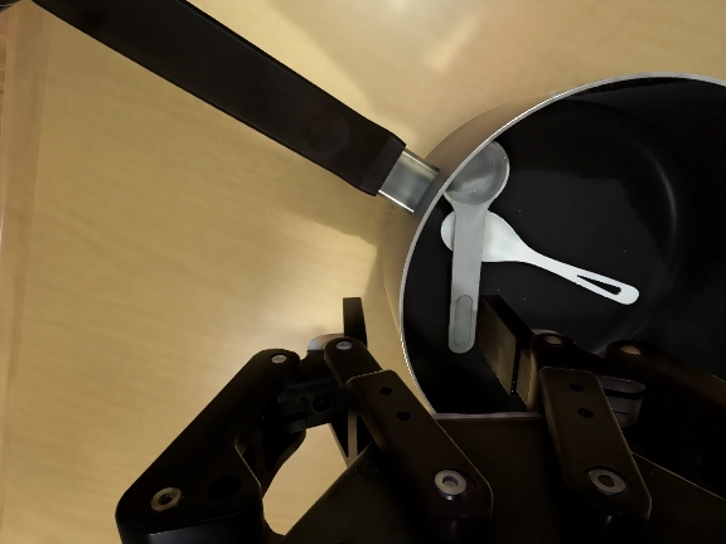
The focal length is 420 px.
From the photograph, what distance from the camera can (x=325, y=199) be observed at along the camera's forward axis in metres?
0.273

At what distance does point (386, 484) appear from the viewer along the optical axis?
0.077 meters

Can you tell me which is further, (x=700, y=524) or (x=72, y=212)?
(x=72, y=212)

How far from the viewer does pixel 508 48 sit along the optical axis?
0.824 ft

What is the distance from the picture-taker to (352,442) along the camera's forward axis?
10.3cm

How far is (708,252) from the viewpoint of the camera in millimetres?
270

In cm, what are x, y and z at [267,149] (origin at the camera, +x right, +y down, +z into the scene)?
(-6.1, -7.7, 26.1)

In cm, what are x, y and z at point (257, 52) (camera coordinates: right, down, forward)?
(-4.2, -8.8, 16.5)

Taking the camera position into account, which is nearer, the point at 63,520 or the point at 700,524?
the point at 700,524

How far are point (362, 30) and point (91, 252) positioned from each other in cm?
22.6

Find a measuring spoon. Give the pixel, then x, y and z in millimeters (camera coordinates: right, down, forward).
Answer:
(493, 159), at (79, -69, 261)

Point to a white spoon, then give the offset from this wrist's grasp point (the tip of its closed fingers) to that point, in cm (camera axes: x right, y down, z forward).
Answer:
(509, 246), offset (7.4, -3.5, 11.1)

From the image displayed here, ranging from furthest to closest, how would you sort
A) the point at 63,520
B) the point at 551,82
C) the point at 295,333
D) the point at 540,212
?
the point at 63,520
the point at 295,333
the point at 540,212
the point at 551,82

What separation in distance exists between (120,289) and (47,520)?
0.233 meters

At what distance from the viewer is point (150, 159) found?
259mm

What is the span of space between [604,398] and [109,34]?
0.653 feet

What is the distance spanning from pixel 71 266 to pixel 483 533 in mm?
309

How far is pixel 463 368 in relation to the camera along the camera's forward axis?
30.8 centimetres

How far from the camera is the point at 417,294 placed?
0.293 m
